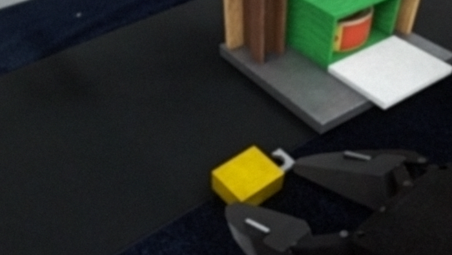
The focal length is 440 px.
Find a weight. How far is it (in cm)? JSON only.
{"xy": [245, 186], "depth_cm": 33.4}
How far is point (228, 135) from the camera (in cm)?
40.3
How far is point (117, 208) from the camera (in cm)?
35.2
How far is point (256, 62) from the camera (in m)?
0.46
